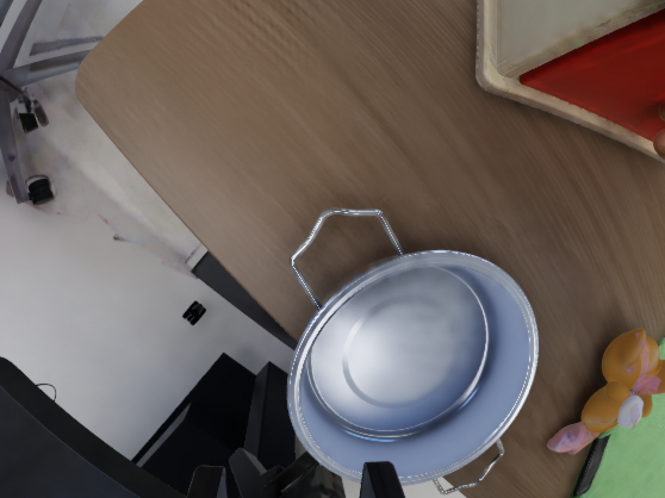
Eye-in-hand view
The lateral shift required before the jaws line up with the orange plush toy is 0.169 m to the right.
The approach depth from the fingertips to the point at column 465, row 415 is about 0.064 m.
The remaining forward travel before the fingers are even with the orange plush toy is 0.050 m.
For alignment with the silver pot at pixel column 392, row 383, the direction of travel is right.
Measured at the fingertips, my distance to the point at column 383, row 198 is 0.108 m.
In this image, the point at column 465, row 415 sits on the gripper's right.
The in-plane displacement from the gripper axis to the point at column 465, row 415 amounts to 0.079 m to the right and 0.023 m down.
